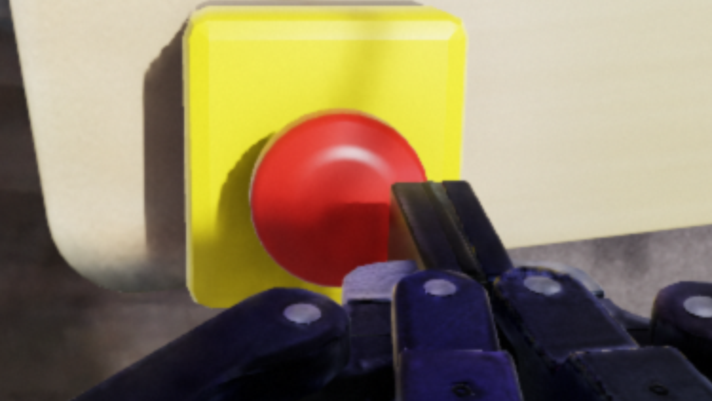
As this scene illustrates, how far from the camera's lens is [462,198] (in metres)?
0.160

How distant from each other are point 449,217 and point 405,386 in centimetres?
5.8

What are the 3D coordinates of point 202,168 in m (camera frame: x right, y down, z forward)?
(-0.036, -0.008, 0.229)

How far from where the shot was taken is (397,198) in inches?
6.35

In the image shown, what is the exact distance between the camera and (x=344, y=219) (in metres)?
0.199

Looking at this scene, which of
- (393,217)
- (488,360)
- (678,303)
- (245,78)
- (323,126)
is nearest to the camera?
(488,360)

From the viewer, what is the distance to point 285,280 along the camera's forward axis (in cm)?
23.8

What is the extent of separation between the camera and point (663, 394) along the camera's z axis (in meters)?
0.099

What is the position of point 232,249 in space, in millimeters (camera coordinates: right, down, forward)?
(-30, 12, 235)

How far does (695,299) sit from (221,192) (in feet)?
0.425

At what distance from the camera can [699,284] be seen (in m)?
0.129

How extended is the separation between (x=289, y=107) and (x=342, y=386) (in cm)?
11.9

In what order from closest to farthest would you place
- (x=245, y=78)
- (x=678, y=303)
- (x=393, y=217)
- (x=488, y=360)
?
(x=488, y=360) → (x=678, y=303) → (x=393, y=217) → (x=245, y=78)

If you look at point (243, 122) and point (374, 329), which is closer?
point (374, 329)

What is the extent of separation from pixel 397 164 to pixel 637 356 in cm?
10.0

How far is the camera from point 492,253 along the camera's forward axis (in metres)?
0.141

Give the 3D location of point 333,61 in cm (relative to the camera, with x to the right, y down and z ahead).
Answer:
(-0.5, -3.2, 22.5)

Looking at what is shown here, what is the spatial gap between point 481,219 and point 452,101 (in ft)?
0.277

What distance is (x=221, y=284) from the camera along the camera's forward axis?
0.776ft

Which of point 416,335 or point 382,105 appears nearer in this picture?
point 416,335

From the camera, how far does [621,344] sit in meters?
0.116

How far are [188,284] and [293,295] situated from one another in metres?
0.122

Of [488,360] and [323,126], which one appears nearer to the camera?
[488,360]
